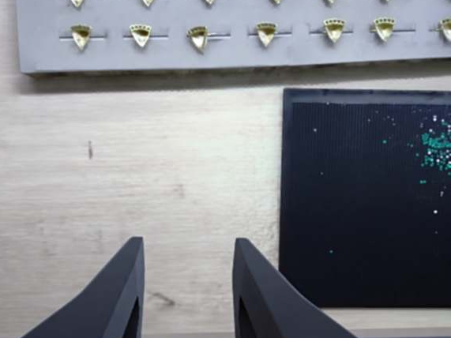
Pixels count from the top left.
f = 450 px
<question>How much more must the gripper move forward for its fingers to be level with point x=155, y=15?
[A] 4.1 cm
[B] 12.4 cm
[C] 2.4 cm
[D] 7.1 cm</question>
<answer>[B] 12.4 cm</answer>
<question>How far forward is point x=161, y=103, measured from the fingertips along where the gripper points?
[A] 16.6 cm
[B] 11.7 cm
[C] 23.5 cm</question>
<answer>[B] 11.7 cm</answer>
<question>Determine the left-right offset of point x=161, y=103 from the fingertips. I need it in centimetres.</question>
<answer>1.3 cm to the left</answer>
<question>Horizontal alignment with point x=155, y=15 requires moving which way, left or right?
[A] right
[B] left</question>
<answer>[B] left</answer>
